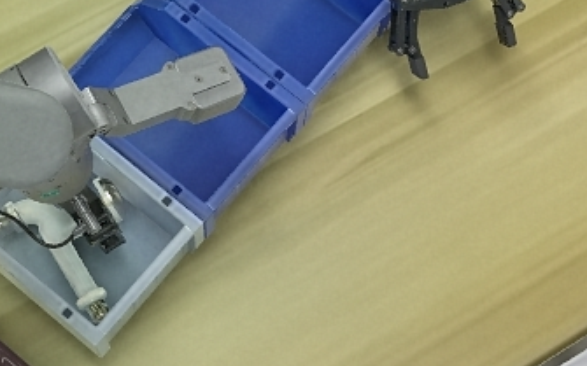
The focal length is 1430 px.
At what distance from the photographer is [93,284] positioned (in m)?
1.137

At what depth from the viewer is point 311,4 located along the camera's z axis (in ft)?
4.042

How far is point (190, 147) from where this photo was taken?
3.905ft

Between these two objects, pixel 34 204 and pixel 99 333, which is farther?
pixel 34 204

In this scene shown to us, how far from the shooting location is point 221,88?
3.222 feet

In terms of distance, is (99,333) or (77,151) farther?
(99,333)

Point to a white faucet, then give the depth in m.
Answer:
(65, 261), 1.137 m

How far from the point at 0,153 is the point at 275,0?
0.471 metres

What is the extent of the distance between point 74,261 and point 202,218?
117 millimetres

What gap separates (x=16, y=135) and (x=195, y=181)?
1.257 feet

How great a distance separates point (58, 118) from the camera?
813 millimetres

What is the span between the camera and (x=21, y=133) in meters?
0.808

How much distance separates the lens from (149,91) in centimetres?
95.8

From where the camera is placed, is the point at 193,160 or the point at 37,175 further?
the point at 193,160

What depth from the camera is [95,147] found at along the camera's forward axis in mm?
1108

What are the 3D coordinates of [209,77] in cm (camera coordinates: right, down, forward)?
(-5.8, -7.2, 97.8)

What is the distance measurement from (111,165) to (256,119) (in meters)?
0.150

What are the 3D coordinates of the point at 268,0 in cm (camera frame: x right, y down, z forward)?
(-2.1, -15.7, 123.1)
